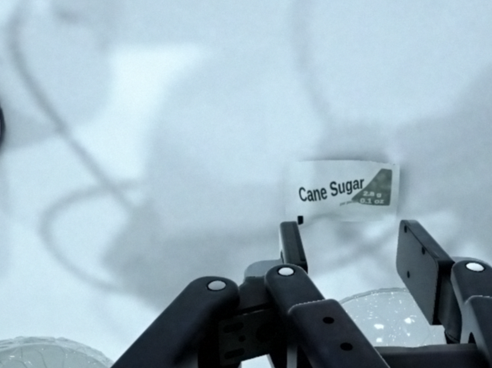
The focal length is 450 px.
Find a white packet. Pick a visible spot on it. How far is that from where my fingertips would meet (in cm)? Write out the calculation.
Where the fingertips would meet: at (346, 242), depth ~ 17.3 cm
White packet: at (365, 193), depth ~ 20.7 cm
Forward = object depth - fingertip depth = 20.7 - 17.3 = 3.4 cm
Right of the fingertips ~ 1.4 cm
Down from the fingertips ~ -1.7 cm
Straight-line distance = sqrt(forward**2 + right**2 + down**2) = sqrt(3.4**2 + 1.4**2 + (-1.7)**2) = 4.1 cm
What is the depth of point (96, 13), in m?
0.192
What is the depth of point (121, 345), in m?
0.242
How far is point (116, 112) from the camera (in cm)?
20.5
